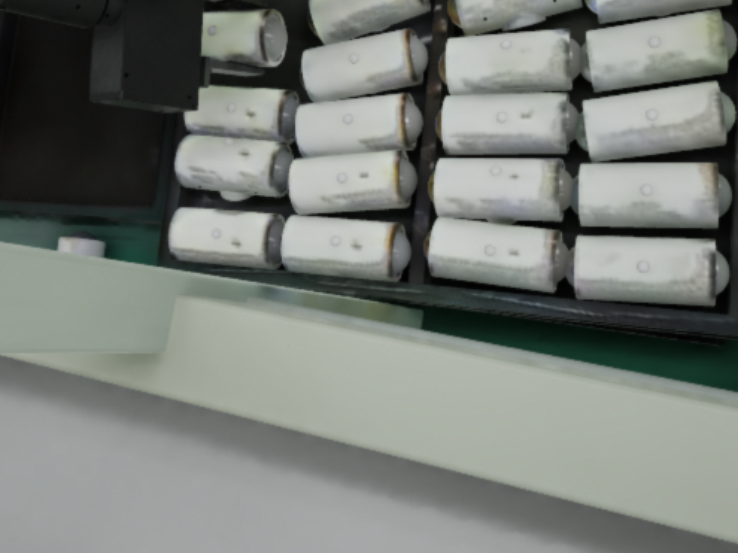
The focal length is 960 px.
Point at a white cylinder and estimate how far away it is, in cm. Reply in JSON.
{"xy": [612, 203], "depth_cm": 77.0}
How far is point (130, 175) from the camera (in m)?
1.097
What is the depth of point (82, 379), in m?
0.580
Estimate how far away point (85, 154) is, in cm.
112.7
